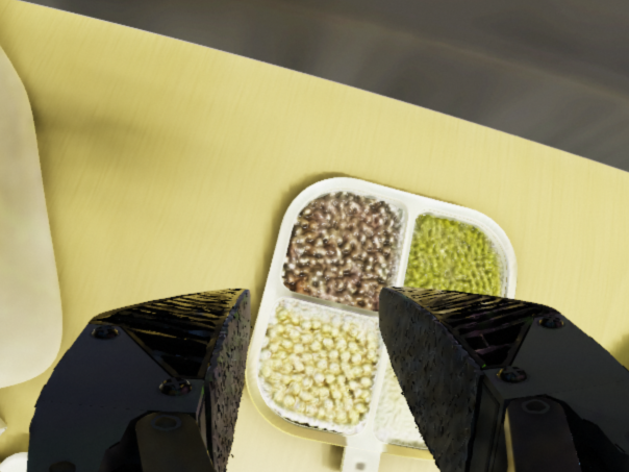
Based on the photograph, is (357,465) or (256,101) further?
(256,101)

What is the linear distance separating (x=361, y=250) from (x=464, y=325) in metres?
0.267

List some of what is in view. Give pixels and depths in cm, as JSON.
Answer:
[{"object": "white divided tray", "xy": [356, 450], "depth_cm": 33.6}]

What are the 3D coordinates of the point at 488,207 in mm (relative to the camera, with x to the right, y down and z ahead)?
(128, -18, 408)

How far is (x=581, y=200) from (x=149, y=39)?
361 millimetres

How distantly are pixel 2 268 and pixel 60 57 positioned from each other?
0.210m

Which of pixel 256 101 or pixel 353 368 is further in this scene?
pixel 256 101

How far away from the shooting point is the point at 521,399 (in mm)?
76

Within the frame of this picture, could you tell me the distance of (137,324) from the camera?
0.104m

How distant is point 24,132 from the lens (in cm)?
32.2

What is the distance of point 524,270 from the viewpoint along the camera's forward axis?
401 millimetres

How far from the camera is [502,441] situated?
0.076 meters

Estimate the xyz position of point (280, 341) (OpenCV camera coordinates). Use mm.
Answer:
(-20, 65, 348)

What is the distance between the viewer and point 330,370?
0.349 meters

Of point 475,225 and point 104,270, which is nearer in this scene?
point 104,270

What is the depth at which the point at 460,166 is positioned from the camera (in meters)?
0.413

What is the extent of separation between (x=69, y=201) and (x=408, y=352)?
30.6cm

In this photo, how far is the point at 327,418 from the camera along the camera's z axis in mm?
340
